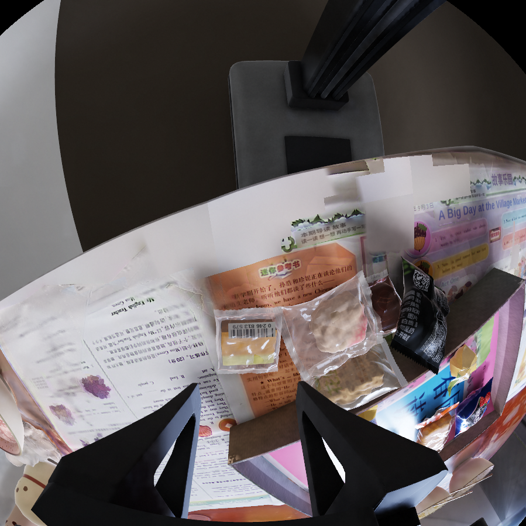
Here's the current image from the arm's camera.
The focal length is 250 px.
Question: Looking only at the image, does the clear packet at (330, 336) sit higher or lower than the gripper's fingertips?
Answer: higher

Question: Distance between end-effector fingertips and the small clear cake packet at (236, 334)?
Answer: 38 mm

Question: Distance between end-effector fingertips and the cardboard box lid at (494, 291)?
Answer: 221 mm

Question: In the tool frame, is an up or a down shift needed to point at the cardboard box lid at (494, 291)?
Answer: up

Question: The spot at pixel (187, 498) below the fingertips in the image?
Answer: yes

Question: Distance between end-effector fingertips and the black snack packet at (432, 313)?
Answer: 123 mm

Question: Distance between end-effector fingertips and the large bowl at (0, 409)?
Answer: 283 mm

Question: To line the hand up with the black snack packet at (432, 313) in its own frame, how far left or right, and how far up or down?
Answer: 117 mm right, then 29 mm up

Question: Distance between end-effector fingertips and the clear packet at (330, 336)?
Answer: 58 mm

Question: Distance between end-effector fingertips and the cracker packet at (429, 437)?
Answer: 237 mm

